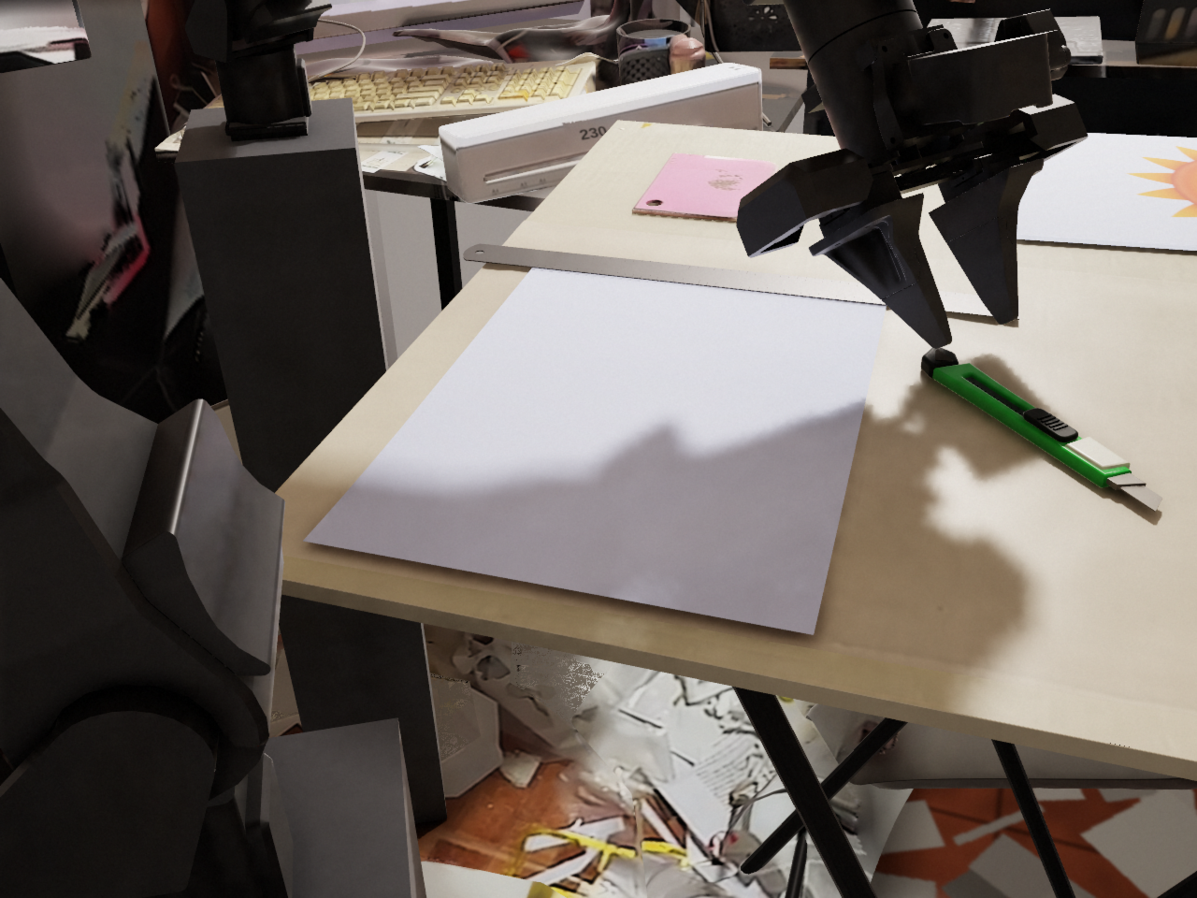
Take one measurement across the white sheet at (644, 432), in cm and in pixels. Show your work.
True span ≈ 21.4 cm
Edges: (429, 393), (849, 470)
Span in pixels = √((849 − 429)² + (470 − 393)²) = 427 px
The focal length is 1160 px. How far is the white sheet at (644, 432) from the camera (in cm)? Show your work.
Distance = focal length × true span / span in pixels = 1160 × 21.4 / 427 = 58.1 cm
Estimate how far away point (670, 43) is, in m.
1.349
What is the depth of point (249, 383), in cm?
102.5
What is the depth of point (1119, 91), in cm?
134.7
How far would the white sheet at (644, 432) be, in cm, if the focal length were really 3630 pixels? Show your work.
Distance = focal length × true span / span in pixels = 3630 × 21.4 / 427 = 181.9 cm
